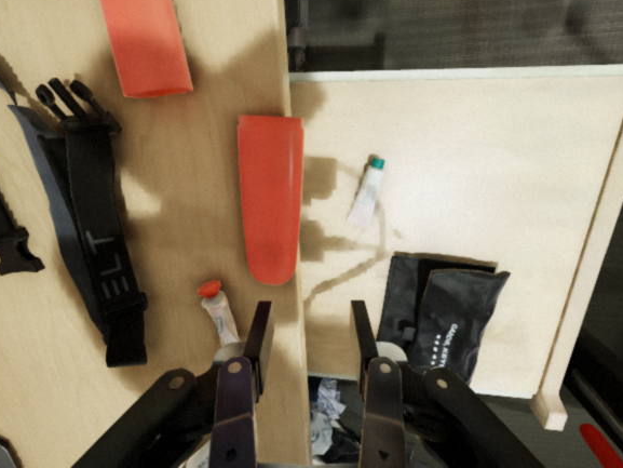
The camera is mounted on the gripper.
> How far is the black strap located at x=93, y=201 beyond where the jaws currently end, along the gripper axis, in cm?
5.9 cm
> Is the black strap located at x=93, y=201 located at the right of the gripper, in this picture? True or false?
False
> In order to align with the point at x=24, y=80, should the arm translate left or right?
Left
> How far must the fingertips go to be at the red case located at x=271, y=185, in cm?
8.2 cm
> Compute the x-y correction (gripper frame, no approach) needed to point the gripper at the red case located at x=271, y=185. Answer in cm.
Left: 2.6 cm; up: 6.1 cm
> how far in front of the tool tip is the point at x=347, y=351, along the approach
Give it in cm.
13.2 cm
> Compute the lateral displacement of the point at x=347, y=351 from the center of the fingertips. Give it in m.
Right: 0.041 m
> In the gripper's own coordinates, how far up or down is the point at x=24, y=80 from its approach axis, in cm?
Up: 12.8 cm
